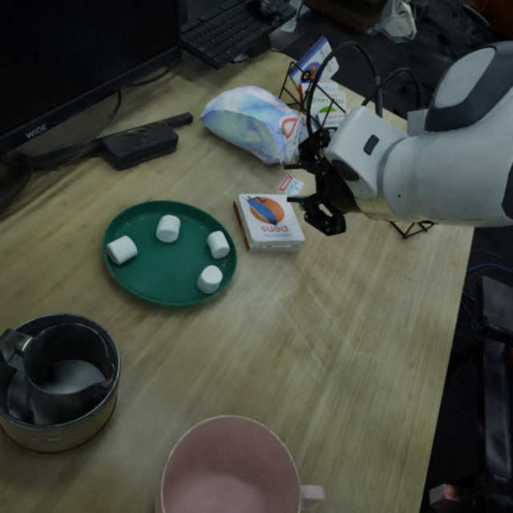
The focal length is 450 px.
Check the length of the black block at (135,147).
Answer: around 5.1 inches
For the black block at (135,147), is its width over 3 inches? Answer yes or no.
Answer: No
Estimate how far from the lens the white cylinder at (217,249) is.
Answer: 25.2 inches from the camera.
